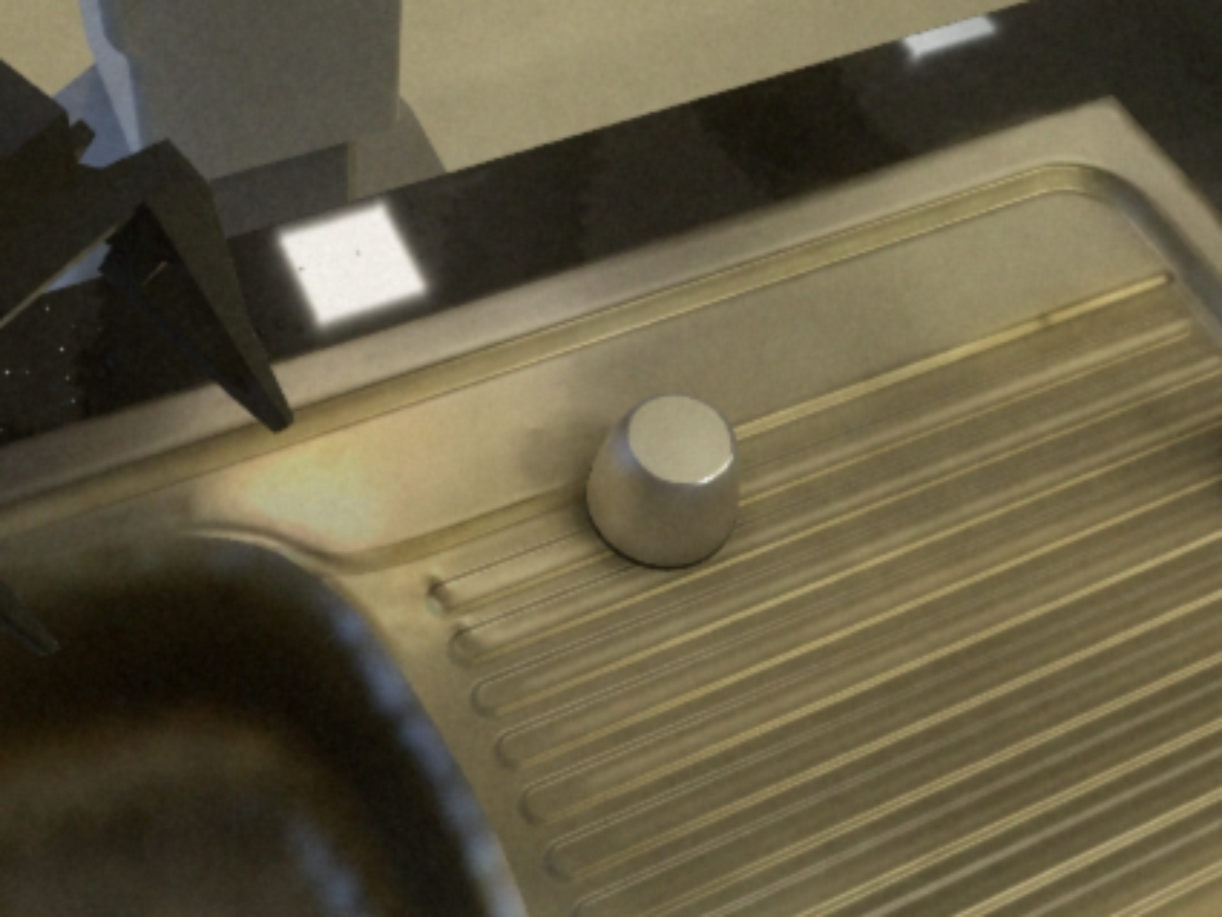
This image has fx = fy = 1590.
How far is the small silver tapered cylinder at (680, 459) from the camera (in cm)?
66.6
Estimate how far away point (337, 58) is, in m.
0.94
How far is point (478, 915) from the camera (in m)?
0.60
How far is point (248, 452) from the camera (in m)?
0.69
